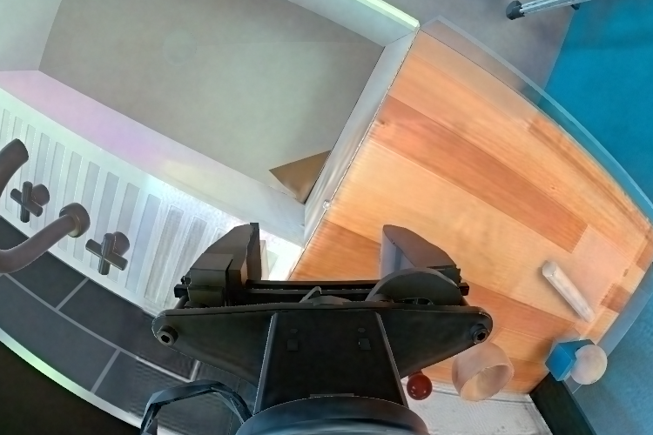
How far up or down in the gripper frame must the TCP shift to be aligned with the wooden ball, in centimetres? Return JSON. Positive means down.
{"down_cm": 14.5}

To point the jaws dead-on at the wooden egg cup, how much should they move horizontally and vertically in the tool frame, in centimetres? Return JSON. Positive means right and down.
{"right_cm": 11.9, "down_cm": 10.8}

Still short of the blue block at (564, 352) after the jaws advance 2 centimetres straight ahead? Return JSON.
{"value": true}

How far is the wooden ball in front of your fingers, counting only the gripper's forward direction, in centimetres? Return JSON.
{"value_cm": 3.3}

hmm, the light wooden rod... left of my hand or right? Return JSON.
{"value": "right"}

